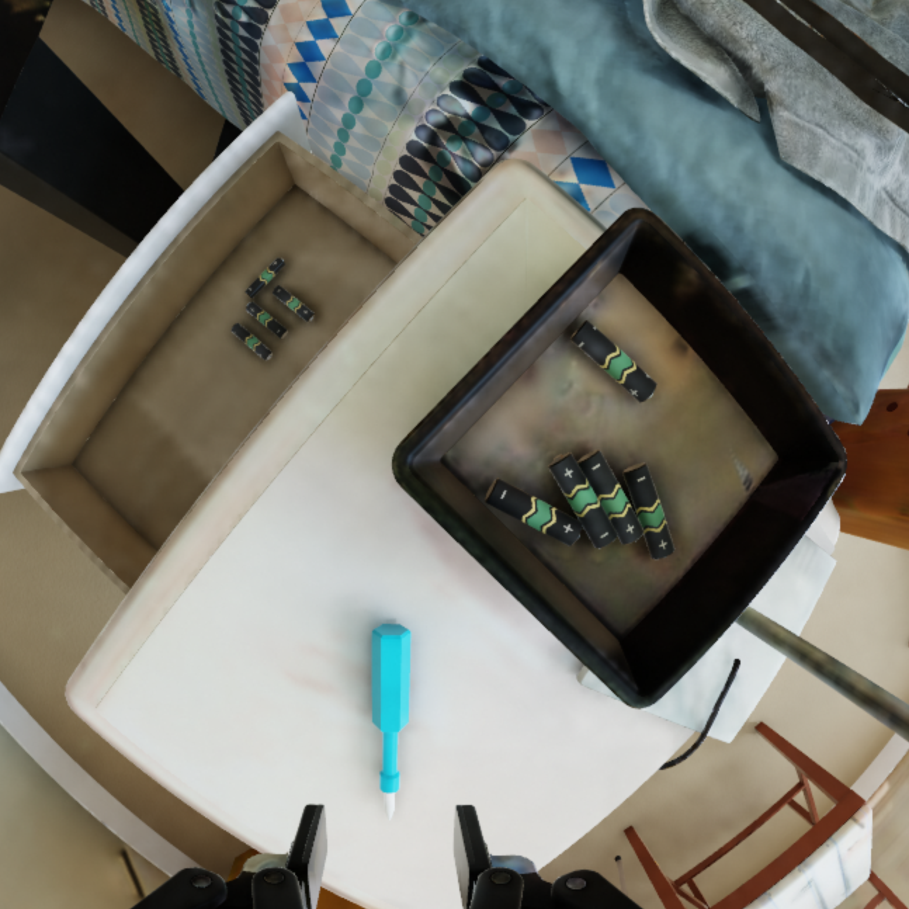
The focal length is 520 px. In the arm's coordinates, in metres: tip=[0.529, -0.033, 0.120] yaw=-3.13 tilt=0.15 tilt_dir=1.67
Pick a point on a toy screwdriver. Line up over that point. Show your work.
Toy screwdriver: at (385, 654)
Spot straight below the gripper: (390, 668)
Offset right in the image ≈ -0.002 m
Offset up in the image ≈ 0.009 m
Image right, in the arm's axes = (cos(yaw), sin(yaw)) = (cos(-3.13), sin(-3.13)) = (-1.000, -0.012)
Image up, in the arm's axes = (-sin(yaw), cos(yaw)) = (0.012, -1.000)
Move = offset right * image right + offset up * image up = -0.002 * (-1.000, -0.012) + 0.009 * (0.012, -1.000) = (0.002, -0.009) m
Goal = tip + move = (0.529, -0.033) + (0.002, -0.009) = (0.531, -0.042) m
Distance to move = sqrt(0.002^2 + (-0.009)^2) = 0.009 m
Lined up already (within 0.02 m)? 0.009 < 0.02, so yes
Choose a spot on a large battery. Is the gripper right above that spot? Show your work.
Large battery: at (604, 530)
Spot straight below the gripper: (390, 668)
Offset right in the image ≈ 0.102 m
Offset up in the image ≈ 0.083 m
Image right, in the arm's axes = (cos(yaw), sin(yaw)) = (cos(-3.13), sin(-3.13)) = (-1.000, -0.012)
Image up, in the arm's axes = (-sin(yaw), cos(yaw)) = (0.012, -1.000)
Move = offset right * image right + offset up * image up = 0.102 * (-1.000, -0.012) + 0.083 * (0.012, -1.000) = (-0.101, -0.084) m
Goal = tip + move = (0.529, -0.033) + (-0.101, -0.084) = (0.428, -0.117) m
Distance to move = sqrt((-0.101)^2 + (-0.084)^2) = 0.131 m
Lined up (within 0.02 m)? 0.131 >= 0.02, so no
